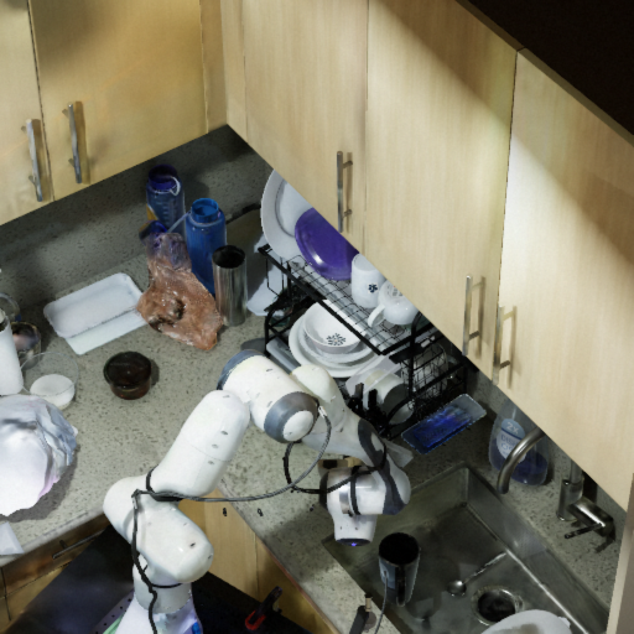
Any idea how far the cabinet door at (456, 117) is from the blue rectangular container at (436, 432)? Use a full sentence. As the crow flies, the cabinet door at (456, 117) to the blue rectangular container at (436, 432) is 106 centimeters.
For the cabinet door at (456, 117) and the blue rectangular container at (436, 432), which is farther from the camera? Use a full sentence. Of the cabinet door at (456, 117) and the blue rectangular container at (436, 432), the one with the larger depth is the blue rectangular container.
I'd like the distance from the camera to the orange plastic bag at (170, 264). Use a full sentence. The estimated depth of the orange plastic bag at (170, 264) from the camera is 479 centimeters.
